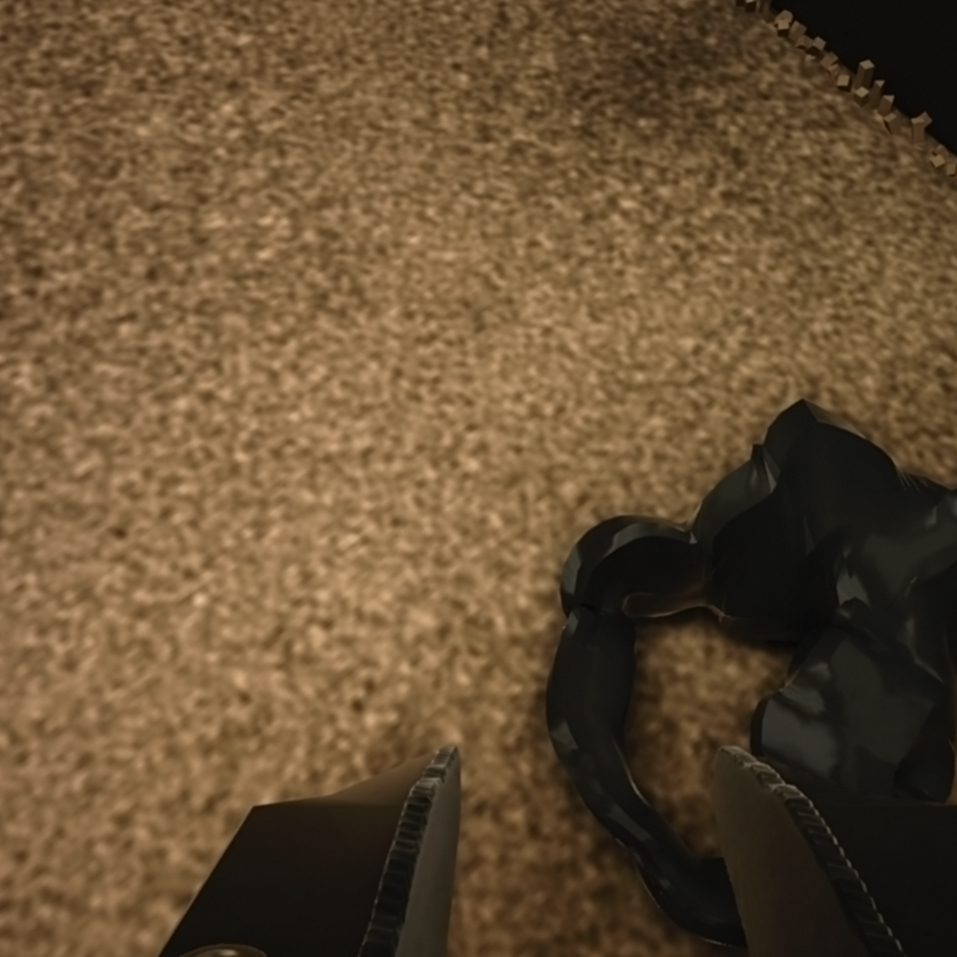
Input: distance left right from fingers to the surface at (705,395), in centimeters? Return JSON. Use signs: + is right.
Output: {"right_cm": 2.1}
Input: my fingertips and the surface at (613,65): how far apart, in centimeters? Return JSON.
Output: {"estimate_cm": 14.0}
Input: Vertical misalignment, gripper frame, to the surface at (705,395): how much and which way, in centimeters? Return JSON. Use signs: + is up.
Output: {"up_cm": 3.9}
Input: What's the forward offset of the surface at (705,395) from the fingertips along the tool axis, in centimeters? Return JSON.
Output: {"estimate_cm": 6.2}
